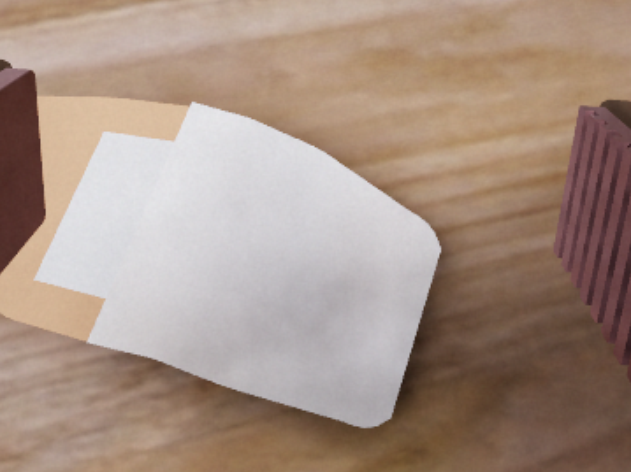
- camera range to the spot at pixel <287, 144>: 165 millimeters
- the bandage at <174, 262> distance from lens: 157 millimeters
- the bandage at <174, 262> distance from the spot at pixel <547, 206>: 77 millimeters
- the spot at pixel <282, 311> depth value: 156 millimeters
